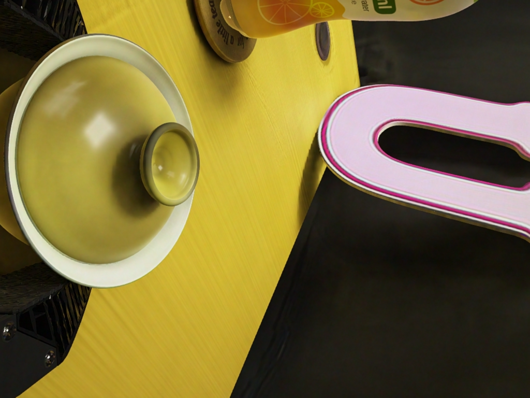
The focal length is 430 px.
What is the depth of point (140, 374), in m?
0.262
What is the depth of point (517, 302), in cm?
40.8
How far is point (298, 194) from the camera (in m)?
0.491
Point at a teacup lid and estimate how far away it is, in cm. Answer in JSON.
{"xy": [87, 156], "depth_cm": 13.8}
